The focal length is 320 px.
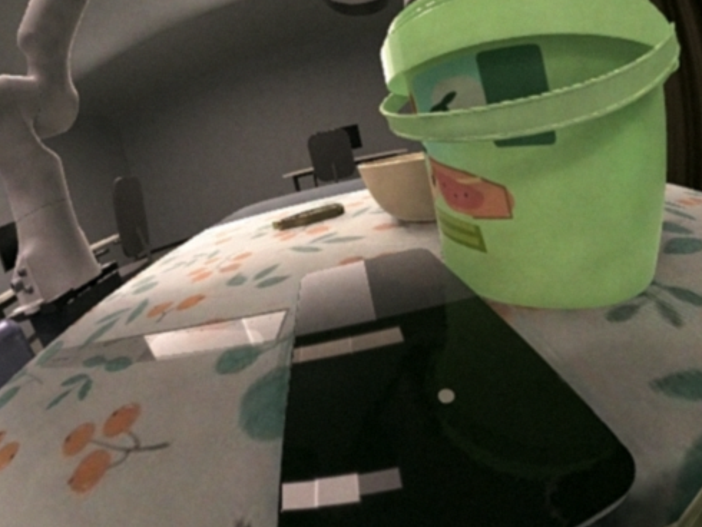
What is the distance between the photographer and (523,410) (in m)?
0.061

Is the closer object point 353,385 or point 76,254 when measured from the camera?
point 353,385

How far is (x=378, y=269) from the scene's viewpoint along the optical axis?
16.3 centimetres

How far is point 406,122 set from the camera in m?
0.103

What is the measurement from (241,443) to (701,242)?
263mm

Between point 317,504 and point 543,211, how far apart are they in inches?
4.20

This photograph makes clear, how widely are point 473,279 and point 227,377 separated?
0.109m

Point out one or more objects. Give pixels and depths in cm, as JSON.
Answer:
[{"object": "clear plastic ruler", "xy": [86, 355], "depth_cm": 15.0}, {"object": "black smartphone", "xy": [480, 450], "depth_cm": 5.5}, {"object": "green plastic bucket", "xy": [523, 118], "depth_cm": 6.7}]

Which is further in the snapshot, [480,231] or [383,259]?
[383,259]

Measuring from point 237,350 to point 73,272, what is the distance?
0.446 m

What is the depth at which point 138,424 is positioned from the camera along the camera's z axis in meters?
0.091

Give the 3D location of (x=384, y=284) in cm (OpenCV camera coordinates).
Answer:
(1.5, 0.9, 14.5)

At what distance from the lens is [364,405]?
7.6 cm

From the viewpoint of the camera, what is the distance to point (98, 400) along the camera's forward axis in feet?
0.355

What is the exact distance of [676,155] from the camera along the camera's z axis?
26.5 cm

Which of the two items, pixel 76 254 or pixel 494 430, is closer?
pixel 494 430

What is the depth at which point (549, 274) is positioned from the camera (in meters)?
0.101

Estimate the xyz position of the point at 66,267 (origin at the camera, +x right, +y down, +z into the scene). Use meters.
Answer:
(-0.436, -0.002, 0.358)
